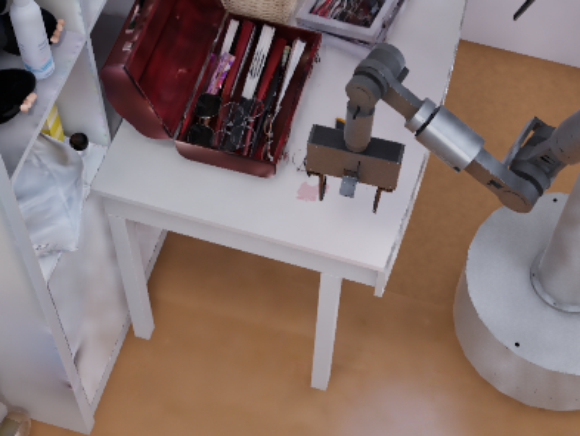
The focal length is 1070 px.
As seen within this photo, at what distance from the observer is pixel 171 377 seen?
279.3 centimetres

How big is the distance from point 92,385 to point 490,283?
3.286ft

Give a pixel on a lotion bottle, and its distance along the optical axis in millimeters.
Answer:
[34,24], 1802 millimeters

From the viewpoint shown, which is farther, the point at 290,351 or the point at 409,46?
the point at 290,351

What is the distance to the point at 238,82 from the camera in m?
2.369

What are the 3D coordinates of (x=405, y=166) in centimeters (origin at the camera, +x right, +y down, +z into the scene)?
(24.4, -11.0, 227.2)

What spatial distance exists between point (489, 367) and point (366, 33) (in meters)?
0.902

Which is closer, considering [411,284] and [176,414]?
[176,414]

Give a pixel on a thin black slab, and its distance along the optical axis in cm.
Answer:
[270,95], 233.3 cm

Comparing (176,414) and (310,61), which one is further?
(176,414)

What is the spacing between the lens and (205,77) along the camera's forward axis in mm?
2311

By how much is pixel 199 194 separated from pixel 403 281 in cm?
91.2

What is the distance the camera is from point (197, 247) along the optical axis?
9.838ft

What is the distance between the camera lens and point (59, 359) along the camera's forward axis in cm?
232.9

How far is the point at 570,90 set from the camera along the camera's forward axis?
3.321 m

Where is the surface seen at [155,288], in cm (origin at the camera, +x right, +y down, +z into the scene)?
(-36.4, 19.2, 292.8)

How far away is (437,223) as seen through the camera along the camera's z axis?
120.27 inches

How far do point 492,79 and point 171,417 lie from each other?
145.2 centimetres

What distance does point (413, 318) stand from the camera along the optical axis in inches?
113.99
